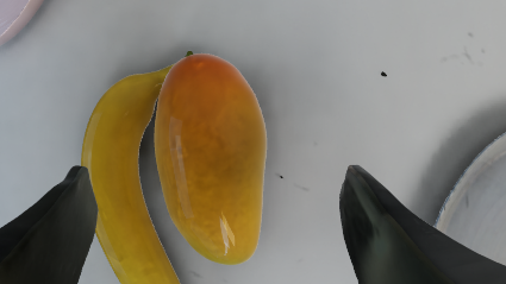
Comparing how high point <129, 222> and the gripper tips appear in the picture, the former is lower.
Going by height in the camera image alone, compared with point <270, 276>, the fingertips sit higher.
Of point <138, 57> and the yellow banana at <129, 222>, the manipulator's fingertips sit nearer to the yellow banana at <129, 222>.
